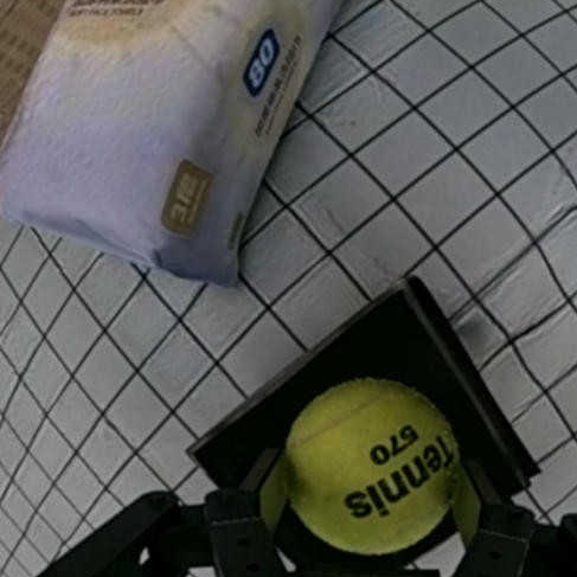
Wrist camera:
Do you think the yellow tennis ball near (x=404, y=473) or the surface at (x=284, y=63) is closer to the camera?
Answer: yellow tennis ball near (x=404, y=473)
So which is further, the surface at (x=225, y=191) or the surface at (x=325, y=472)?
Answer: surface at (x=225, y=191)
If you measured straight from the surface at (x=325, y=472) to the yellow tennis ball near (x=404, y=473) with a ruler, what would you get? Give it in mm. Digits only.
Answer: 25
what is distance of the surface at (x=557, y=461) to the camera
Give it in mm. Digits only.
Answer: 210
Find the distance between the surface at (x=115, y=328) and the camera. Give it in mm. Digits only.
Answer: 272
